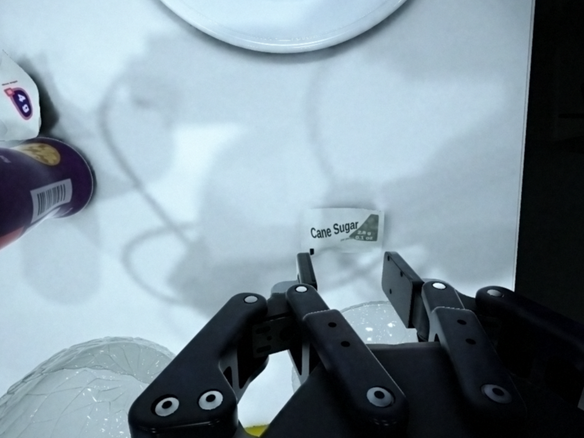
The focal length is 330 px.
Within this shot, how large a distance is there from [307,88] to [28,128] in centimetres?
16.2

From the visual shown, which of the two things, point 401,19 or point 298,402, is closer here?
point 298,402

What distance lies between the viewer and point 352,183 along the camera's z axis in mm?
210

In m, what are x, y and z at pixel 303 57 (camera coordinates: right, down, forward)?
(0.006, -0.092, 0.188)

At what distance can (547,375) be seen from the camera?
0.10 meters

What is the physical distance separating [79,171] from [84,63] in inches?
2.38

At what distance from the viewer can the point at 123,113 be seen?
194 millimetres

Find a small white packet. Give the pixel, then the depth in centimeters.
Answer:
(22, 106), 18.9 centimeters

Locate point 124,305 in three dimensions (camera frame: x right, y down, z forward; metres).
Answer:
(-0.118, 0.061, 0.231)

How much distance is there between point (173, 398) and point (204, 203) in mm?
148

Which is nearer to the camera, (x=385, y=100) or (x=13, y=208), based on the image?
(x=13, y=208)

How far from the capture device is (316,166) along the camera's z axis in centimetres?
20.6

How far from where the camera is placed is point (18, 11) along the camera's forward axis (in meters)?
0.18

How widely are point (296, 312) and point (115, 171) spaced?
0.16 metres

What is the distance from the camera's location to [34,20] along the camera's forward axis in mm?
179

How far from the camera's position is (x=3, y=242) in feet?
0.46

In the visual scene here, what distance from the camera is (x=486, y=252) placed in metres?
0.23

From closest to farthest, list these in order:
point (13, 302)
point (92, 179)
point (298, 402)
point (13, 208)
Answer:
point (298, 402), point (13, 208), point (92, 179), point (13, 302)
